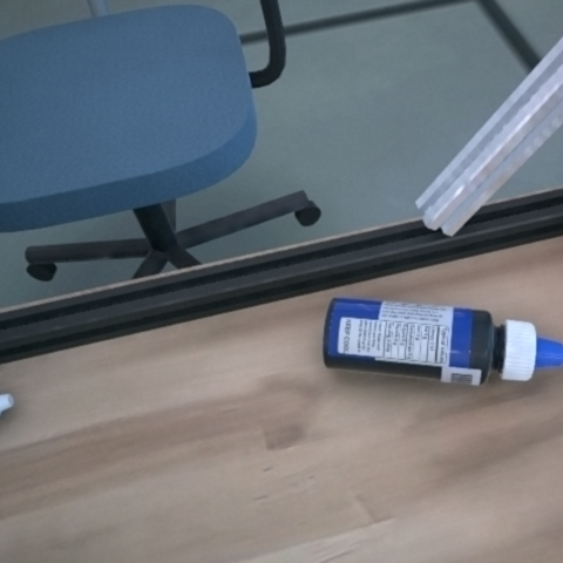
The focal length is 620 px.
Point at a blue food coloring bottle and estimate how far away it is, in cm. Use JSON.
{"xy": [399, 351], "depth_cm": 28.1}
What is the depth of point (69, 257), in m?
1.275
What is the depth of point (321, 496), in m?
0.272
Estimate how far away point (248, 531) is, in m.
0.265
